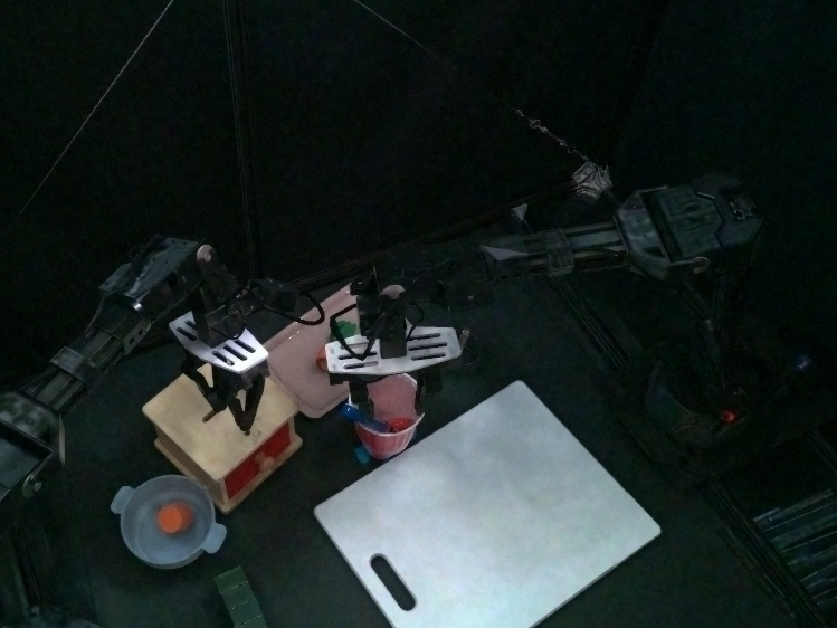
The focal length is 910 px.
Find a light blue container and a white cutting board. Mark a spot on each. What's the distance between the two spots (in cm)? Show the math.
Light blue container: pixel (145, 539), depth ~ 120.0 cm
White cutting board: pixel (550, 505), depth ~ 120.4 cm
Offset across the image ~ 53.4 cm
Depth offset = 120.4 - 120.0 = 0.4 cm
Total distance = sqrt(offset across the image**2 + depth offset**2) = sqrt(53.4**2 + 0.4**2) = 53.4 cm
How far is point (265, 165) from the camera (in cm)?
120.9
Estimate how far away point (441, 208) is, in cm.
144.7
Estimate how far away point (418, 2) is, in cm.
110.1
